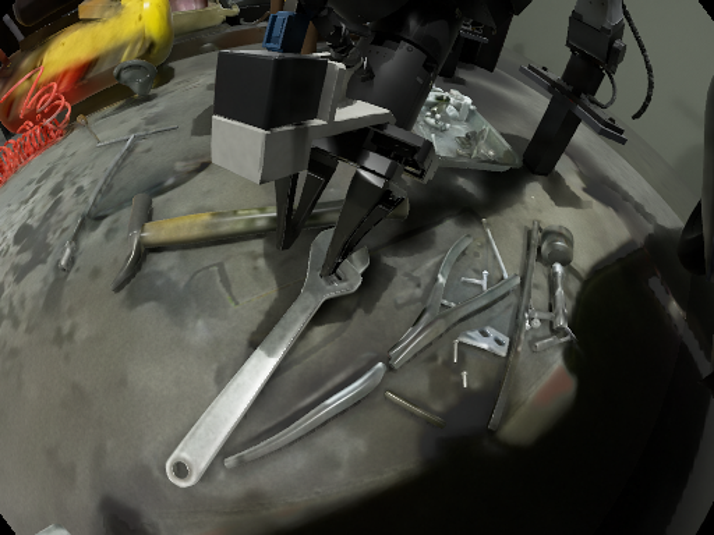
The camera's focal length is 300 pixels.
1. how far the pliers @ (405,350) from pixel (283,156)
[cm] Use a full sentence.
The distance from the pliers @ (405,350) to pixel (283,156) is 18.1 cm.
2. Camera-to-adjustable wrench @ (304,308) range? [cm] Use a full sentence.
From the lens, the adjustable wrench @ (304,308) is about 24.2 cm away.
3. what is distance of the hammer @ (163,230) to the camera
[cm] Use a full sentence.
The camera is separated from the hammer @ (163,230) by 25.4 cm.
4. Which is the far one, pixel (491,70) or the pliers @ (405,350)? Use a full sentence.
As for pixel (491,70) and the pliers @ (405,350), the farther away is pixel (491,70).
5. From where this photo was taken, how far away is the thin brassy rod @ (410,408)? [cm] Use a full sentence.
The estimated depth of the thin brassy rod @ (410,408) from the camera is 21.0 cm.
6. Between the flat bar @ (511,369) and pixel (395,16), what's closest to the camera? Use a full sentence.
Between the flat bar @ (511,369) and pixel (395,16), the one closer to the camera is pixel (395,16).
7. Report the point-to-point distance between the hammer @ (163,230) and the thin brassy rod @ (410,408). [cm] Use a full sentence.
The distance separating the hammer @ (163,230) and the thin brassy rod @ (410,408) is roughly 28.0 cm.
